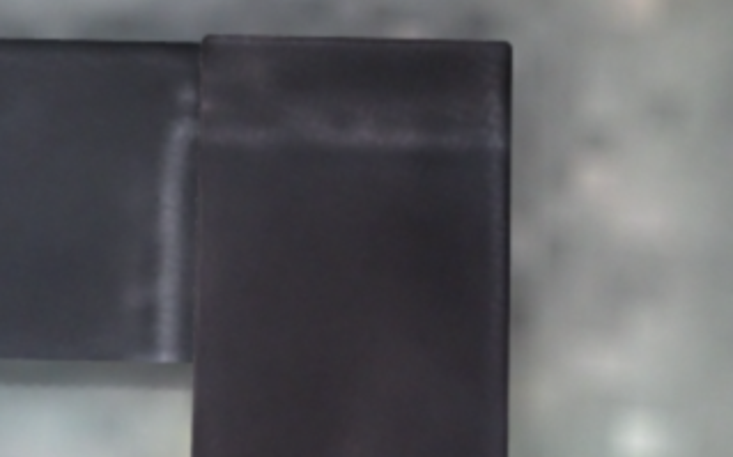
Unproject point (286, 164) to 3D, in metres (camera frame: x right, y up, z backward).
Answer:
(-0.009, 0.007, -0.132)

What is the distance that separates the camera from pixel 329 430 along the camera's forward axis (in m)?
0.130

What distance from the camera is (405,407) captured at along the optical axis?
13.1 centimetres

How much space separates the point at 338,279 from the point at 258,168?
0.048ft

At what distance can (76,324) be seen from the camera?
134mm

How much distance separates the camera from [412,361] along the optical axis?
131 millimetres

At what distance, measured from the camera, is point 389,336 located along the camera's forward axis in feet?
0.431

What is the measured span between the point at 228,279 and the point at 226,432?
0.054 ft

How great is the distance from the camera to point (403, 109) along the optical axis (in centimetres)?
13.3

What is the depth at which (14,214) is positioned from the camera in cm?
13.5

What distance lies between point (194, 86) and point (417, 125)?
0.026m

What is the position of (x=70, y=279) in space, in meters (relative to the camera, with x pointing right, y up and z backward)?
(-0.033, -0.006, -0.135)

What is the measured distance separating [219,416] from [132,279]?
19 mm

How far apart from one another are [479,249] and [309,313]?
0.020 meters

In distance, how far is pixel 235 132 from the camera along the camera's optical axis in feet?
0.432

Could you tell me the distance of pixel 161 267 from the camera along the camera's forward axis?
0.135m

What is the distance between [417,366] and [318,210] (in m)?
0.020

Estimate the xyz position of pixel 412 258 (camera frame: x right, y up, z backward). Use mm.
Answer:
(5, -3, -132)
